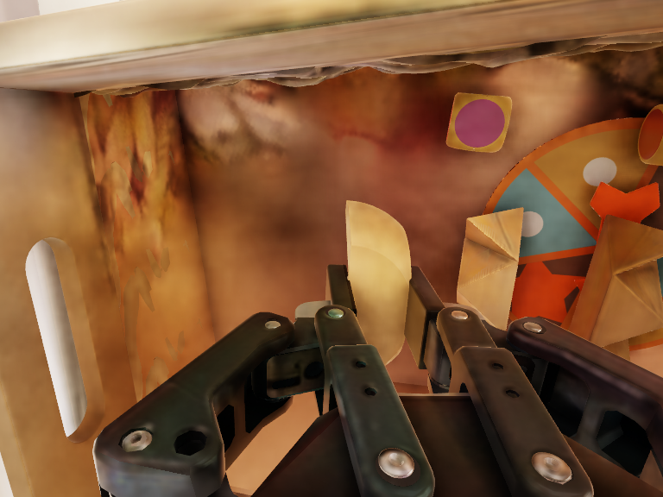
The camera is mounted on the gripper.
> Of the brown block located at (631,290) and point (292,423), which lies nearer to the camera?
Closer: the brown block located at (631,290)
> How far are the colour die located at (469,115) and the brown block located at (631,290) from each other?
I'd say 8 centimeters.
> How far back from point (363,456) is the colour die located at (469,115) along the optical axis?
Roughly 9 centimeters.
